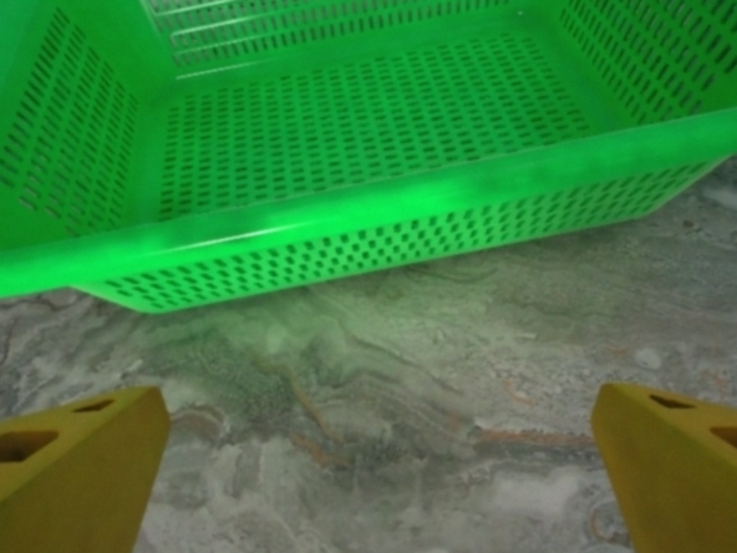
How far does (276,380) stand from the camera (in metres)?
0.21

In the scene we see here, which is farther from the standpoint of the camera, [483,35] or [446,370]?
[483,35]

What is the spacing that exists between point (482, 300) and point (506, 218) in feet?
0.16

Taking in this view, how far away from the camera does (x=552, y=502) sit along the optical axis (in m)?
0.18

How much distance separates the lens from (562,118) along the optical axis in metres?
0.28

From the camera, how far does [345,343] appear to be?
217 millimetres

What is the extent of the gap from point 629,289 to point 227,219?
0.641 ft

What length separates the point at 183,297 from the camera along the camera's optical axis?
208mm

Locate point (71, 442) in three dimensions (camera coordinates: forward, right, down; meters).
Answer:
(0.068, -0.047, 0.026)

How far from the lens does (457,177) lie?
0.438ft

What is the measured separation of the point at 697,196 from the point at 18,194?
0.34 meters

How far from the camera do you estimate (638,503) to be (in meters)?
0.08

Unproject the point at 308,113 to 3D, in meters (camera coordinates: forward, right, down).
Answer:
(0.299, -0.042, -0.114)

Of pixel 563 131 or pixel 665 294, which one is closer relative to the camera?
pixel 665 294

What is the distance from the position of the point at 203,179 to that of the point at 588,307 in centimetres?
23.6

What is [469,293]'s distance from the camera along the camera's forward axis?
22.4 cm

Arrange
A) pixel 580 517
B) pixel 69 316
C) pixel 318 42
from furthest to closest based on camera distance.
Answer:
pixel 318 42
pixel 69 316
pixel 580 517

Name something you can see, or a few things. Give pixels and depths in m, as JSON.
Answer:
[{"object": "green plastic basket", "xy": [98, 40], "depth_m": 0.272}]
